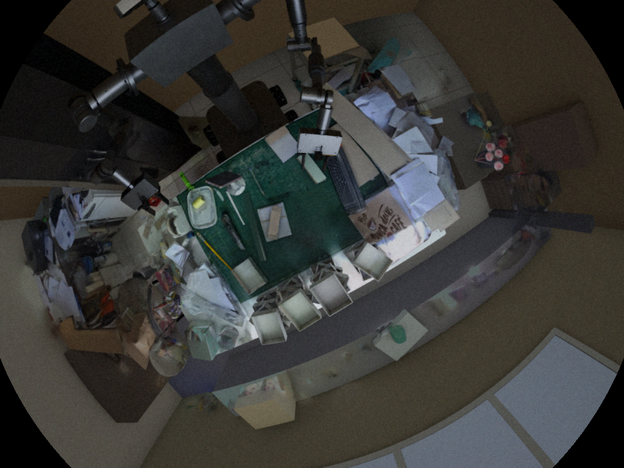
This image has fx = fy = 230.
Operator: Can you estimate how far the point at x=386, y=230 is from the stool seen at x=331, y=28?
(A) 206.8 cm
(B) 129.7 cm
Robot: B
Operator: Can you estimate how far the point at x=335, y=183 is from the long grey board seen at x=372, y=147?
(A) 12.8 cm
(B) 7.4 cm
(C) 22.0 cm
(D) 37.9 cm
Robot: C
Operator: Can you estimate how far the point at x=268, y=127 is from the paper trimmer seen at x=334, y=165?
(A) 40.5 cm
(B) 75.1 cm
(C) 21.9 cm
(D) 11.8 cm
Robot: B
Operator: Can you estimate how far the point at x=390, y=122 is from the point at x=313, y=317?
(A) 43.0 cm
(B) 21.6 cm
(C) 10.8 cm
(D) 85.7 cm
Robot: D
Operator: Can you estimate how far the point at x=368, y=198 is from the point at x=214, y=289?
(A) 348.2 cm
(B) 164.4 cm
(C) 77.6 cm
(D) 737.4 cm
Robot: C
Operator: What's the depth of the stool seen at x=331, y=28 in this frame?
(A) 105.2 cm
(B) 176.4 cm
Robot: A
